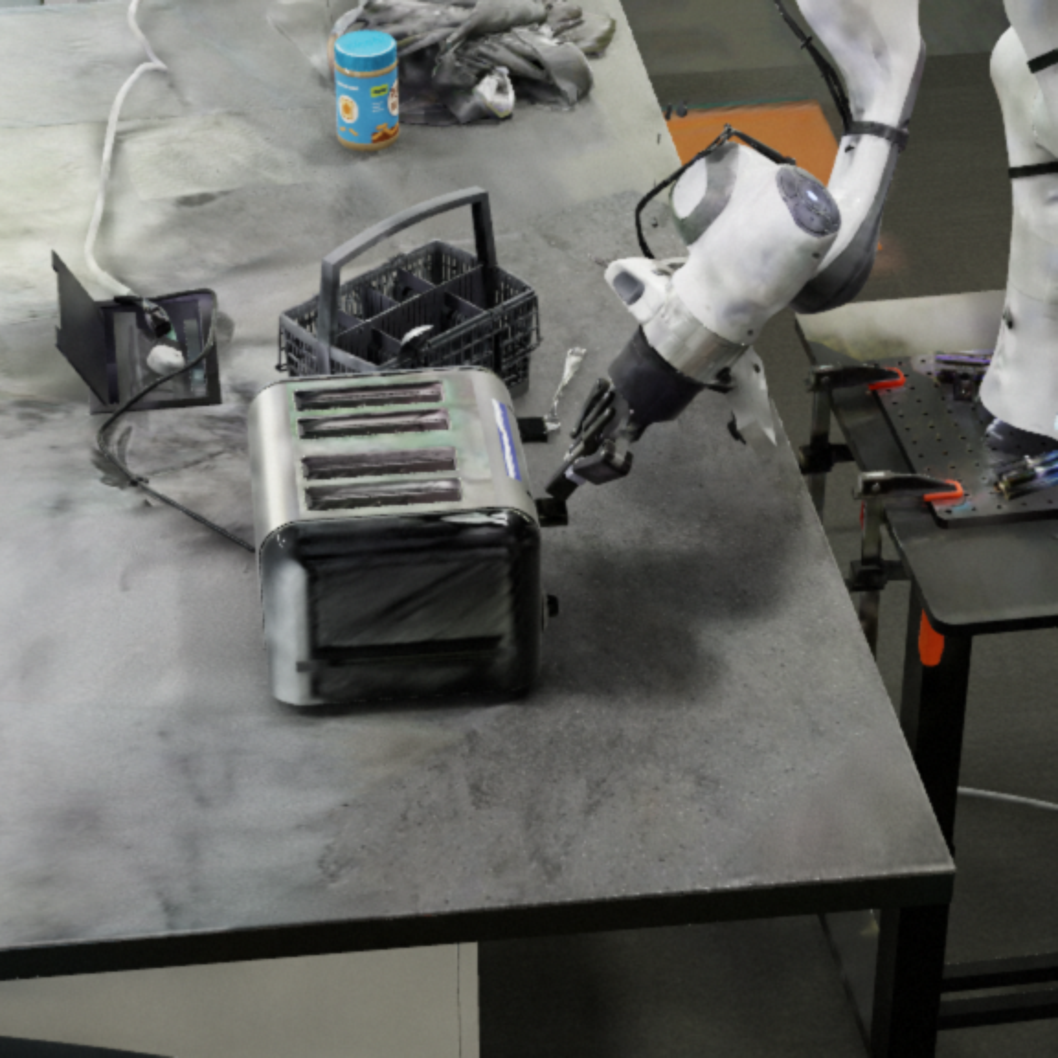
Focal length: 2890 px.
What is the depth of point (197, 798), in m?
2.460
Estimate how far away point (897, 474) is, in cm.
286.7
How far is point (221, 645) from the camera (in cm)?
263.6
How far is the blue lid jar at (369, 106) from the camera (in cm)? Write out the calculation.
Actual size ≈ 7.3 cm
Opposite edges: (336, 106), (398, 106)
Apparent size = 398 - 336 = 62 px
Depth = focal length × actual size / apparent size = 2890 × 7.3 / 62 = 340.3 cm
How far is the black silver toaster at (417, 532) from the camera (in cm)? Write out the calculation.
Actual size ≈ 27.4 cm
Opposite edges: (255, 544), (567, 522)
Apparent size = √((567 - 255)² + (544 - 522)²) = 313 px
Depth = focal length × actual size / apparent size = 2890 × 27.4 / 313 = 253.0 cm
